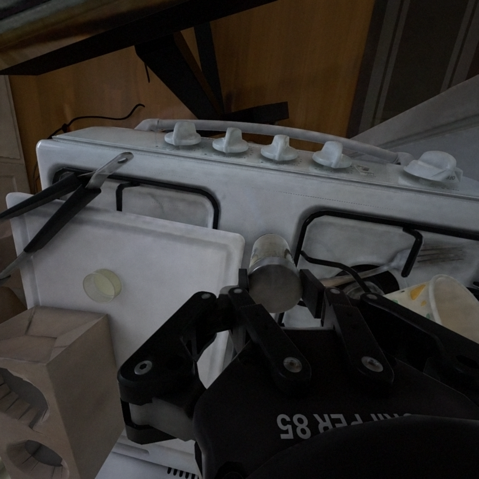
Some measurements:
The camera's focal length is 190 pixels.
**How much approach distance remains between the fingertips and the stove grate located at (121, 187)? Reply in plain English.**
About 8.4 cm along the axis.

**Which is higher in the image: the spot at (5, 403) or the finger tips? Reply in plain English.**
The finger tips are higher in the image.

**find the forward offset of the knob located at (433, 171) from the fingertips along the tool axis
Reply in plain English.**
Approximately 9.4 cm.

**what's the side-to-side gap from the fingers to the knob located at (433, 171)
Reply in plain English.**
Probably 21.1 cm right.

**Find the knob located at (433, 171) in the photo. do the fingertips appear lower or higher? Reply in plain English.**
The fingertips are lower in the photo.

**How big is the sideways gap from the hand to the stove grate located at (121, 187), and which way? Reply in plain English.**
Estimate: 16.4 cm left.

